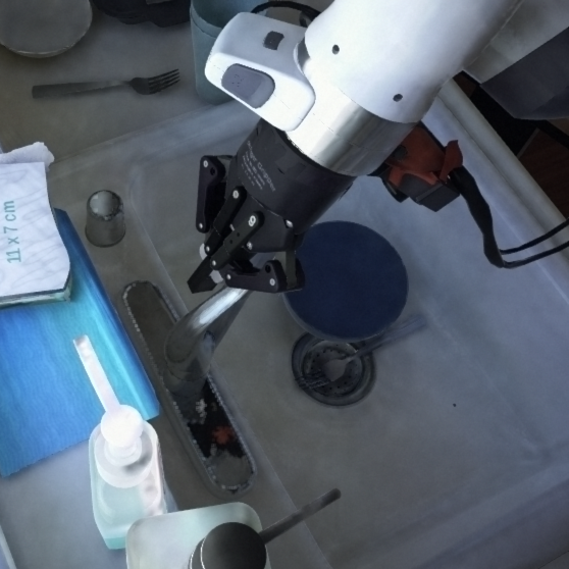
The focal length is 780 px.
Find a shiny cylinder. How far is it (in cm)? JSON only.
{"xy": [101, 214], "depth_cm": 84.2}
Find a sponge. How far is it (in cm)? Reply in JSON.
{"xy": [4, 200], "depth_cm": 57.7}
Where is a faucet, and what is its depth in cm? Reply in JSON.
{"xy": [199, 345], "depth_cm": 69.6}
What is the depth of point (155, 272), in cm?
87.6
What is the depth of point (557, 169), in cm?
212.7
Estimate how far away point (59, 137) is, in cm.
96.5
